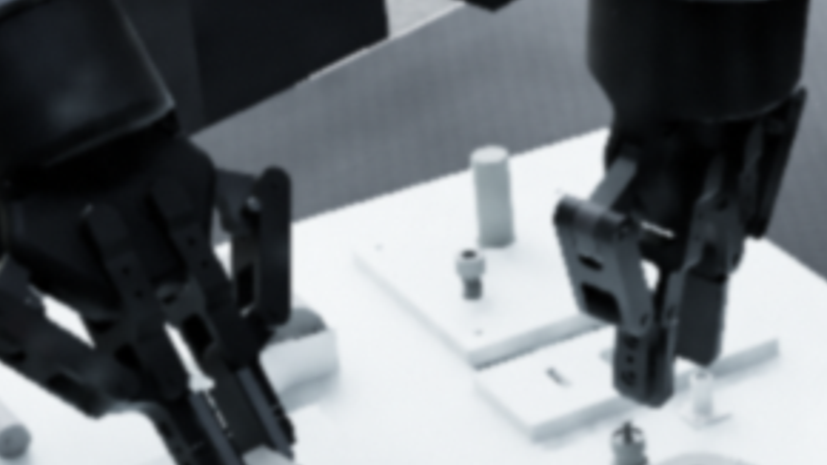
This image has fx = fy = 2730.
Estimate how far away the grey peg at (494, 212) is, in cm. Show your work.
True size ≈ 4.4 cm
Endpoints: (489, 149), (497, 247)
Apparent size = √((497 − 489)² + (247 − 149)²) = 98 px
Distance = focal length × true size ÷ apparent size = 2730 × 4.4 ÷ 98 = 122.6 cm
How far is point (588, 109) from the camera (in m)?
1.339
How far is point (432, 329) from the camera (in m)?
1.139
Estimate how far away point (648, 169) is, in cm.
91.6
